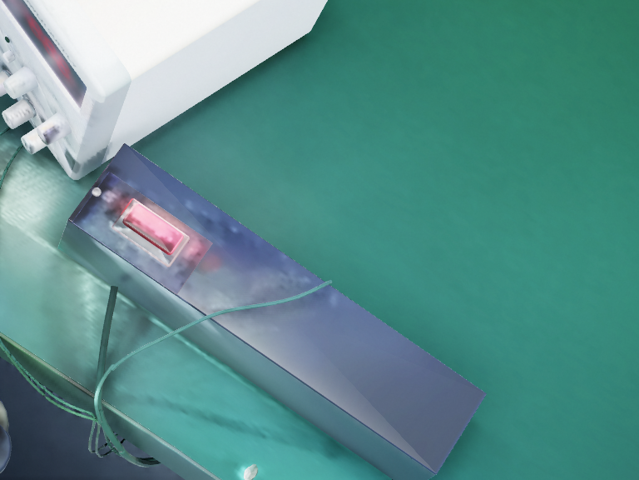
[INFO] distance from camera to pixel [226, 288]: 3.8 feet
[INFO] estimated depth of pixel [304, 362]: 3.8 feet
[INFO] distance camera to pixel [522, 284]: 4.2 feet
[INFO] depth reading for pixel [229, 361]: 4.0 feet
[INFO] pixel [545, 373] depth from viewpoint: 4.1 feet
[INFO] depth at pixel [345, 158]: 4.2 feet
